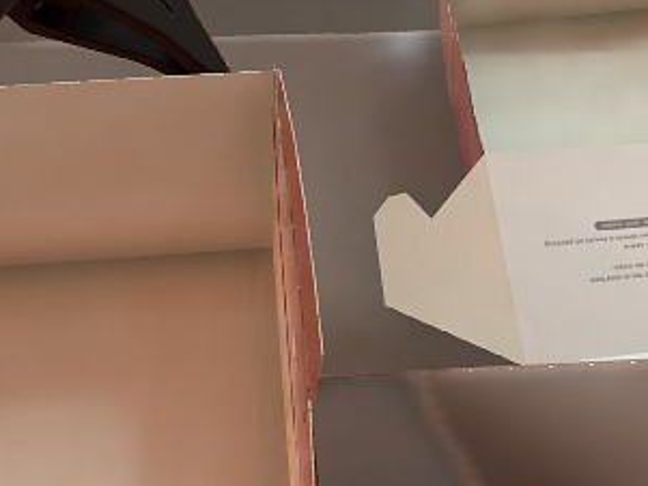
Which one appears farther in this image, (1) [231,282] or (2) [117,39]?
(2) [117,39]

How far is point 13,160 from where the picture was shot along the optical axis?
0.28 metres

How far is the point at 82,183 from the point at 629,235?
349 mm

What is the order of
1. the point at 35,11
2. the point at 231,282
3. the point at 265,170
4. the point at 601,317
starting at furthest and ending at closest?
the point at 601,317, the point at 35,11, the point at 231,282, the point at 265,170

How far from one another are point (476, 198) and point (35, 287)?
318mm

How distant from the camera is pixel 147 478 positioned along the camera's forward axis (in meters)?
0.30

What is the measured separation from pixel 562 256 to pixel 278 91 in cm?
33.8

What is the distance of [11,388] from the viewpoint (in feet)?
1.00

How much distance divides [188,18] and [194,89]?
22.3cm

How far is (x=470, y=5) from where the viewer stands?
70.8cm

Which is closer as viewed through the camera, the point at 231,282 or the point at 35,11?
the point at 231,282

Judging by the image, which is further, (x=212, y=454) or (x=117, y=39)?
(x=117, y=39)

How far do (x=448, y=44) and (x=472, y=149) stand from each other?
0.195 ft

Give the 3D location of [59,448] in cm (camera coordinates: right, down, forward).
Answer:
(-5.7, 4.5, 29.9)

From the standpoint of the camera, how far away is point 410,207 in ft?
2.02

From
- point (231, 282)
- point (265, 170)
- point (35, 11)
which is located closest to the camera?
point (265, 170)

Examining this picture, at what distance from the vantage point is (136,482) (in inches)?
11.65

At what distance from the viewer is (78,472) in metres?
0.30

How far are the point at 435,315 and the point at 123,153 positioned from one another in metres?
0.32

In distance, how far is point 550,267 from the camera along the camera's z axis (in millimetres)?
579

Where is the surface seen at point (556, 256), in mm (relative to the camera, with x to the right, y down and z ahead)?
(100, 6, 582)

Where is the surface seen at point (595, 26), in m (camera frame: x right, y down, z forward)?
(0.144, -0.115, 0.721)

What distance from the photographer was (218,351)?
1.013ft
